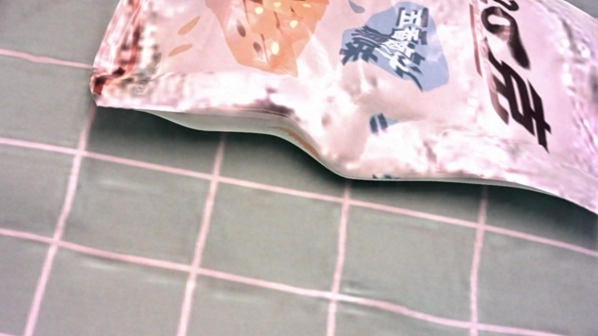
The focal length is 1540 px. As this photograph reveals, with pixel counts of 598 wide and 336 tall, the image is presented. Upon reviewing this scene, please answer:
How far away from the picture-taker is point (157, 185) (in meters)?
0.523

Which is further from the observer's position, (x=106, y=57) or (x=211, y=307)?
(x=106, y=57)

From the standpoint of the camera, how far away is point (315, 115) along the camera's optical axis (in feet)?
1.719

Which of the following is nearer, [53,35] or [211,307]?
[211,307]

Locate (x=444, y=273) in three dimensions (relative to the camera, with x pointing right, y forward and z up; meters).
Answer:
(0.049, 0.520, -0.036)

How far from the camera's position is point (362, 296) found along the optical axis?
1.669 ft

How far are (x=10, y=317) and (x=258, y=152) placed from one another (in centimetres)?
10.8

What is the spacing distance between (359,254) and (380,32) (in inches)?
3.33

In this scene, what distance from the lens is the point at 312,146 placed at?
1.717ft

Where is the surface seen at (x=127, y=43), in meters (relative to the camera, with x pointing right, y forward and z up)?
(-0.060, 0.539, 0.044)

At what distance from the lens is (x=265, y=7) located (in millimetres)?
539

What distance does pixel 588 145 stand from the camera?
550 mm

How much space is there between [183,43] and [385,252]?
0.101 m

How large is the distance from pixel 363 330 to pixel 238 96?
89mm

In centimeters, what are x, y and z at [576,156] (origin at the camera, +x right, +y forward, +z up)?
(9.8, 54.3, 0.4)

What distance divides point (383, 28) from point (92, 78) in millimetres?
107

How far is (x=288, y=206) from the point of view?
0.526 meters

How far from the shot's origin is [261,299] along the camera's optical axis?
0.501 m

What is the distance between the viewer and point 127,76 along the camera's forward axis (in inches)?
20.83
